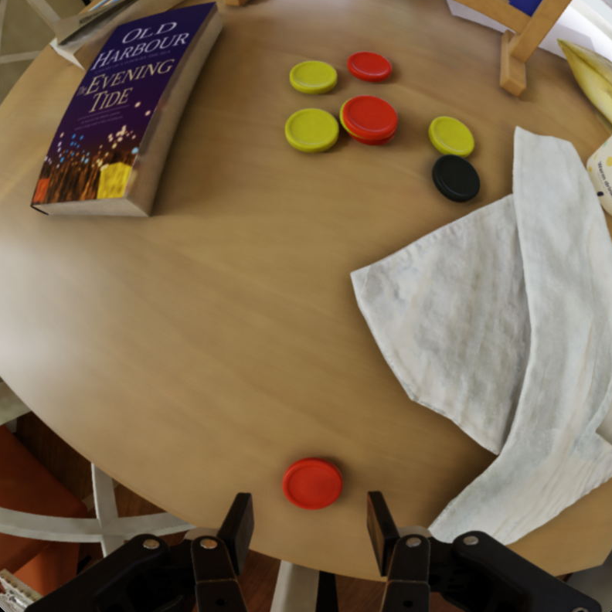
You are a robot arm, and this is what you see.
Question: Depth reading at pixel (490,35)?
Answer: 17.2 cm

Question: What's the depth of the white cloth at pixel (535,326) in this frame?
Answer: 12.7 cm

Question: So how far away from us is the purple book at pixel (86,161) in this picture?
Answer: 13.2 cm

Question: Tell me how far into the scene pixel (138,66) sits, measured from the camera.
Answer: 13.7 cm

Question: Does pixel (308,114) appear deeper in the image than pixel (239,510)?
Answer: yes

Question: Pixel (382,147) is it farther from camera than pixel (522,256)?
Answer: yes

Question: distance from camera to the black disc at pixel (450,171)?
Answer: 15.2 cm

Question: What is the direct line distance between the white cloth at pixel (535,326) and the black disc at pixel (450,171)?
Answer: 10.1 cm

